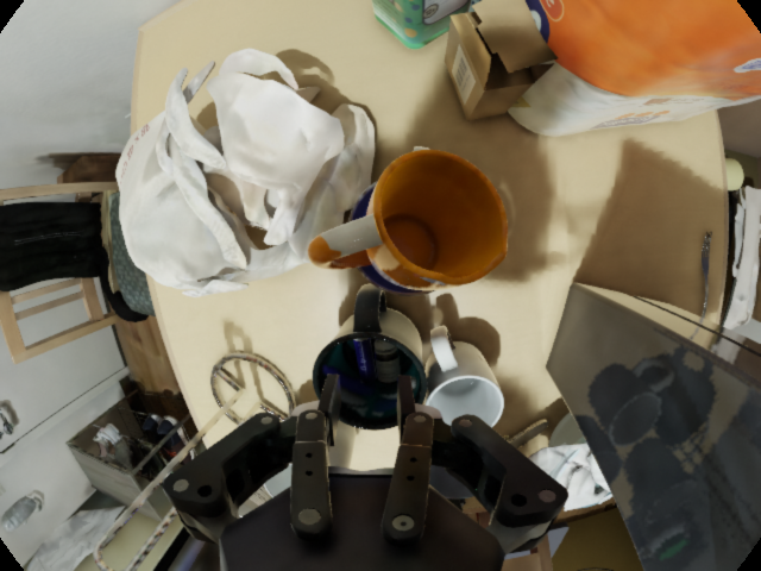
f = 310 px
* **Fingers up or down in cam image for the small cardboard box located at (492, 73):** up
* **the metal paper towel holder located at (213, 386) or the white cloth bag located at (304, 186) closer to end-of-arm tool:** white cloth bag
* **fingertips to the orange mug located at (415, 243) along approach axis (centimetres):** 10.6
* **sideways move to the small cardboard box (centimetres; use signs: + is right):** +9.1
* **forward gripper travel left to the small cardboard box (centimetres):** 6.5
